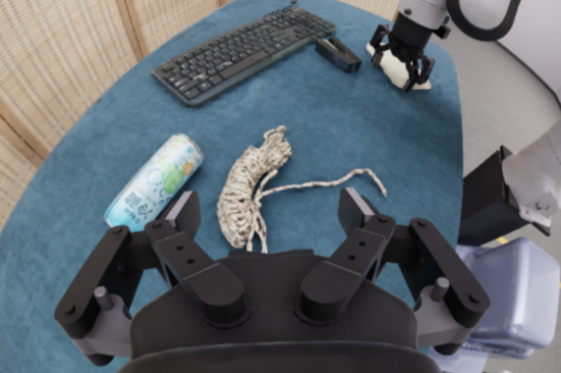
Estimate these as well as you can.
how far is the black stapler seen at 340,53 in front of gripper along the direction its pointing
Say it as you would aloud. Three hundred eighty millimetres
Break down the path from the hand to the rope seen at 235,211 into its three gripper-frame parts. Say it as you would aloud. Thirty-seven millimetres to the left, sixty-five millimetres down and one hundred nine millimetres forward
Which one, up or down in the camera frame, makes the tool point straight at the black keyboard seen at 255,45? Up
